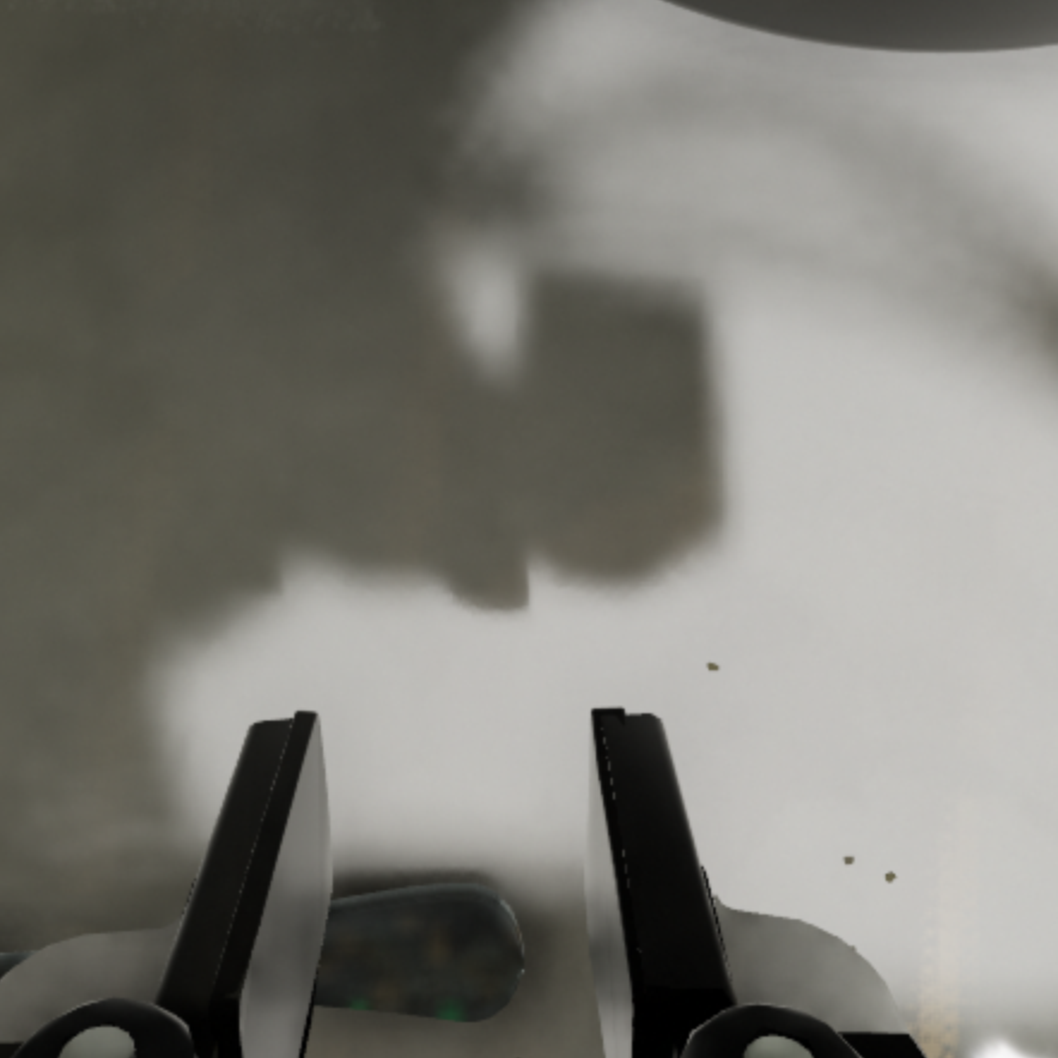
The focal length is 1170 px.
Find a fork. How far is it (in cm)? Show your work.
Position in the image: (391, 958)
Edge pixels: (415, 1014), (429, 885)
Size in the image = √((429 − 415)² + (1014 − 885)²) = 130 px
Physical size ≈ 1.8 cm
Depth = focal length × physical size / size in the image = 1170 × 1.8 / 130 = 16.2 cm
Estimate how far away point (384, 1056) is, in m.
0.165
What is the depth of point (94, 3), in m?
0.166
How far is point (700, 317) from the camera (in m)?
0.159
